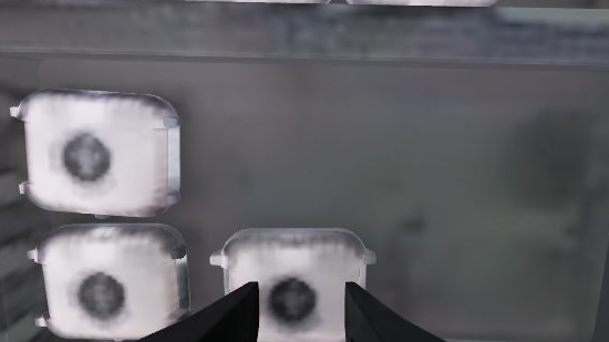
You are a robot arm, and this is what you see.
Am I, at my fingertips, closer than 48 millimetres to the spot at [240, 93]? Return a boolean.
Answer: False
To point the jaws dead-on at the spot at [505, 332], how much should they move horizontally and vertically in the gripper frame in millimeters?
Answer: 68 millimetres to the right, 19 millimetres down.
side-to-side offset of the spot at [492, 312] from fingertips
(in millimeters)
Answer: 63 millimetres to the right.
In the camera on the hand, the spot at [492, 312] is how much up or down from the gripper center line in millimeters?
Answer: 11 millimetres down.
